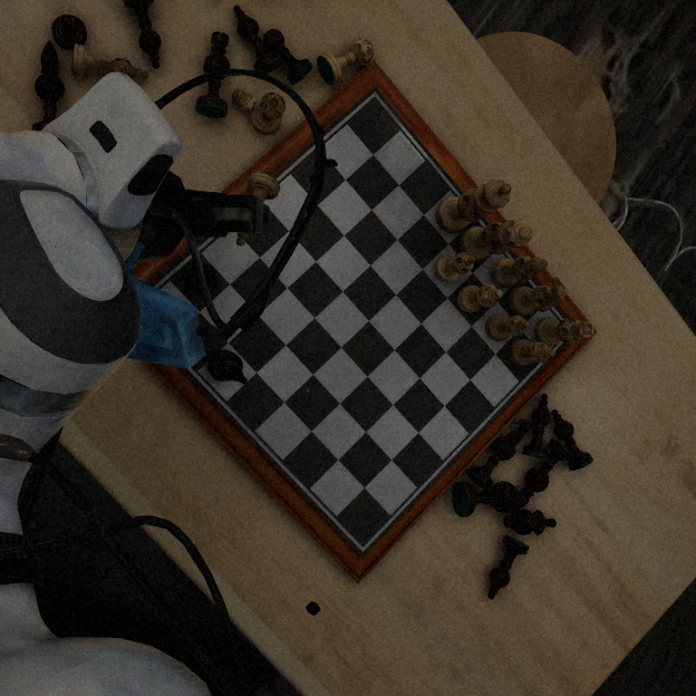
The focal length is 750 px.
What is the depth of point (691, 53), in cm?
201.6
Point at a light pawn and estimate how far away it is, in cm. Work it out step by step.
Location: (256, 182)
Endpoints: (249, 178), (278, 193)
Size in the image = √((278 − 249)² + (193 − 178)²) = 33 px
Physical size ≈ 2.8 cm
Depth = focal length × physical size ÷ size in the image = 750 × 2.8 ÷ 33 = 63.6 cm
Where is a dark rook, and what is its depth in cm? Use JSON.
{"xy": [211, 106], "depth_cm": 71.5}
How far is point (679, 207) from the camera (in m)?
2.003
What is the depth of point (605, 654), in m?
0.851
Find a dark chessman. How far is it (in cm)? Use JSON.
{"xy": [536, 476], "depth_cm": 80.7}
